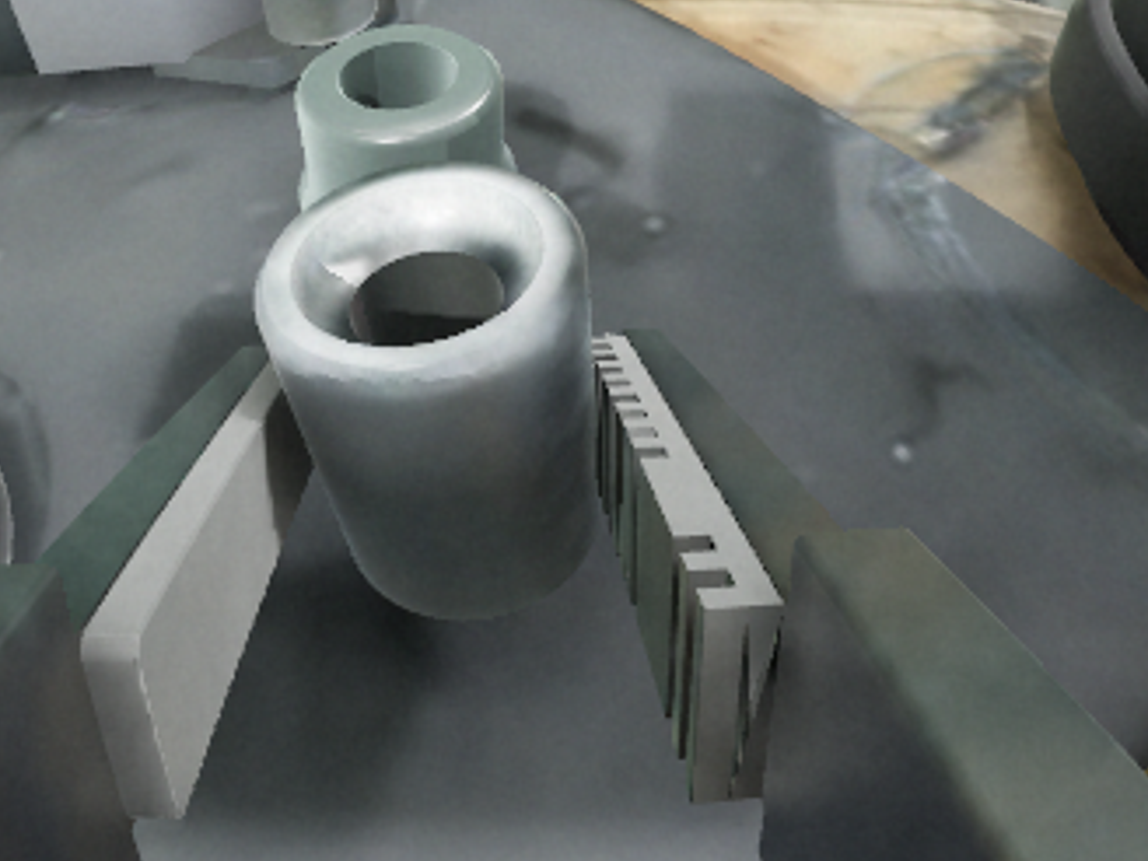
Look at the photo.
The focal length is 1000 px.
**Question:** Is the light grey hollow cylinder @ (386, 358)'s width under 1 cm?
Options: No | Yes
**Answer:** No

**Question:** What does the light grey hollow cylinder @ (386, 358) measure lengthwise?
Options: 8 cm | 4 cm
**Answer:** 4 cm

